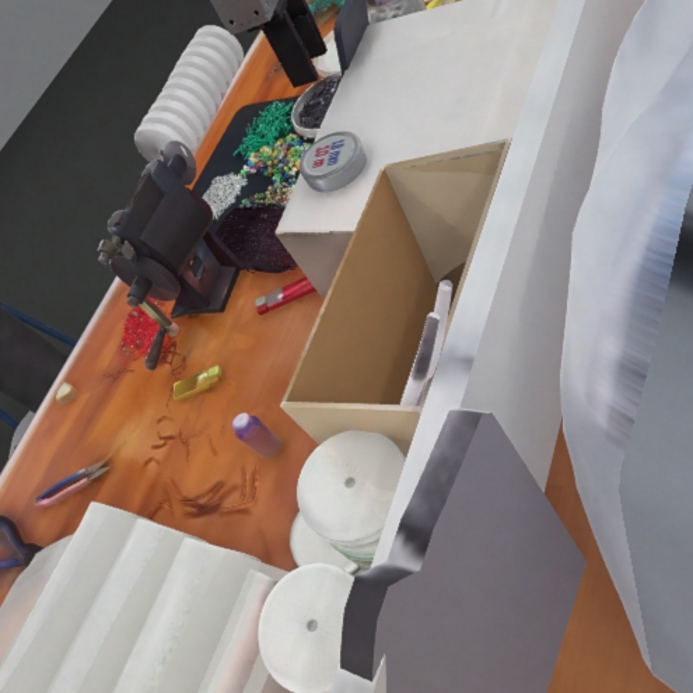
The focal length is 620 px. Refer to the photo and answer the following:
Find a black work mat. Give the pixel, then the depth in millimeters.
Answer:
(226,164), 882 millimeters

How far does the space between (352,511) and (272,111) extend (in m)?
0.717

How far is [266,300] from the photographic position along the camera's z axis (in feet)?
2.229

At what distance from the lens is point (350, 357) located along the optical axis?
422 millimetres

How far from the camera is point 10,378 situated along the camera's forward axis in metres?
1.071

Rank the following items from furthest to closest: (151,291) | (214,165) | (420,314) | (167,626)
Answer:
(214,165) → (151,291) → (420,314) → (167,626)

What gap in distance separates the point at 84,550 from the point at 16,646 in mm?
92

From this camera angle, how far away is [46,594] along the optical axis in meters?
0.495

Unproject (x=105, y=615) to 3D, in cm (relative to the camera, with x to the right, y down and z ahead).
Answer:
(-18.7, 20.9, 45.9)

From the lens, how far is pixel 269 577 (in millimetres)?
424

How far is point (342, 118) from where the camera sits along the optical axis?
624 millimetres

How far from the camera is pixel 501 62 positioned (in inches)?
22.44

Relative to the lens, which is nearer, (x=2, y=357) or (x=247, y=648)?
(x=247, y=648)

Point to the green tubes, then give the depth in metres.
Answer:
(269, 129), 0.873 metres

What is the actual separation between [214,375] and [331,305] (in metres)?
0.288

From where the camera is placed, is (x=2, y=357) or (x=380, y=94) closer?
(x=380, y=94)

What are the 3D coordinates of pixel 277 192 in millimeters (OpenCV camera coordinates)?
(-87, -191, 778)

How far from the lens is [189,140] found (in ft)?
2.114

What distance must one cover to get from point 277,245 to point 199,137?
142mm
